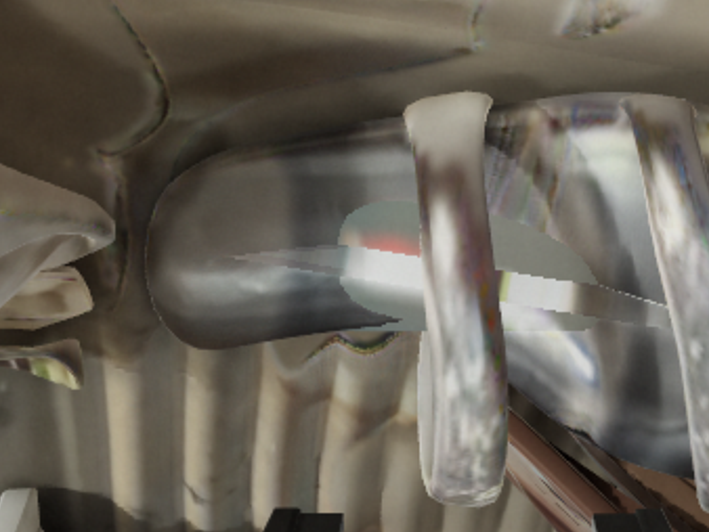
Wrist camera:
Input: depth of the silver sandal seen at (x=542, y=235) relative to the point at (x=487, y=300), how much more
Use centimetres.
Output: 3.4 centimetres
Input: depth of the point at (x=277, y=126) relative to the point at (x=626, y=227), how much more
[a] 8.7 centimetres
[b] 14.8 centimetres
[c] 5.1 centimetres
[d] 25.1 centimetres
Output: c
Input: depth of the point at (x=603, y=218) relative to the point at (x=305, y=520), how much more
[a] 2.7 centimetres
[b] 4.3 centimetres
Output: b
Input: How far from the camera would you say the point at (x=441, y=285) is?
[a] 26.7 centimetres
[b] 15.8 centimetres
Output: b
